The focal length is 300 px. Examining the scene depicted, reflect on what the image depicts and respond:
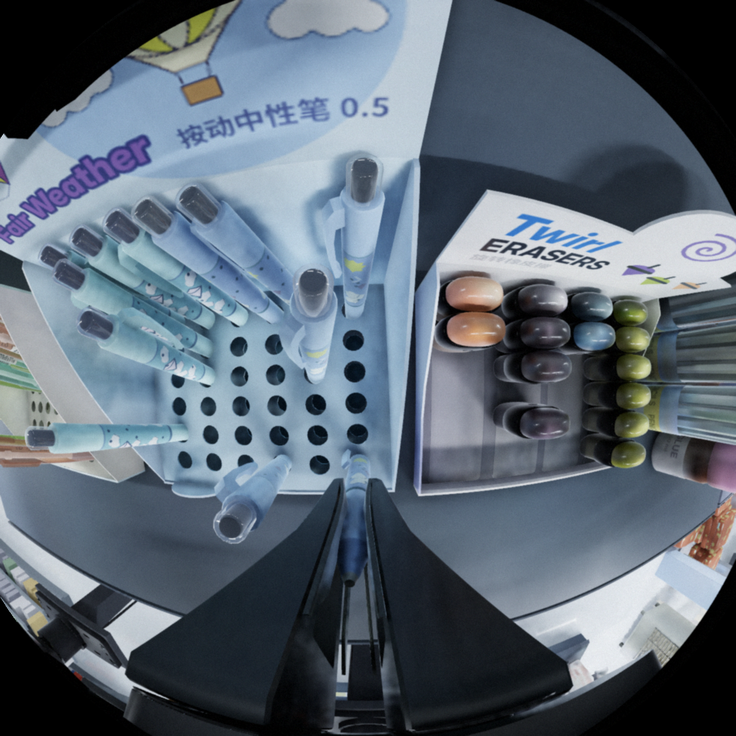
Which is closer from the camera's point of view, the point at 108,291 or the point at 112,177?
the point at 112,177

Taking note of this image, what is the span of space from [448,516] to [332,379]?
0.434ft

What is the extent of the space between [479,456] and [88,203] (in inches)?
9.42

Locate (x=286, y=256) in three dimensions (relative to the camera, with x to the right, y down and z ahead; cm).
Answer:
(-3.4, -4.6, 11.5)

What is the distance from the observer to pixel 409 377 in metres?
0.196

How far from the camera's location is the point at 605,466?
0.589 feet

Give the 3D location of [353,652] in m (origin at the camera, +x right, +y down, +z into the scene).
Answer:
(-0.019, 0.379, 0.270)

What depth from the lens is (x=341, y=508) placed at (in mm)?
71

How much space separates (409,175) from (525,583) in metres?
0.305

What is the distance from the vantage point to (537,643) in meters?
0.022

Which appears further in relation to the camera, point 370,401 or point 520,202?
point 370,401

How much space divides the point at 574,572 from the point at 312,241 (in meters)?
0.346

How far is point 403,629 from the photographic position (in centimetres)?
3.0

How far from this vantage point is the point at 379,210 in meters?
0.067

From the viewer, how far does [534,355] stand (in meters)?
0.146

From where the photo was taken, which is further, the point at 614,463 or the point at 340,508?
the point at 614,463

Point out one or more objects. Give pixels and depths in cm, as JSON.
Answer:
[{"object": "light blue pen", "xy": [355, 200], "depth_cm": 6.3}, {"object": "pale aqua pen", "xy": [100, 436], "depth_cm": 8.5}, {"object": "gel pen", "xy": [247, 248], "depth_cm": 8.1}]

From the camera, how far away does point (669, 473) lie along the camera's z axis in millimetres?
172
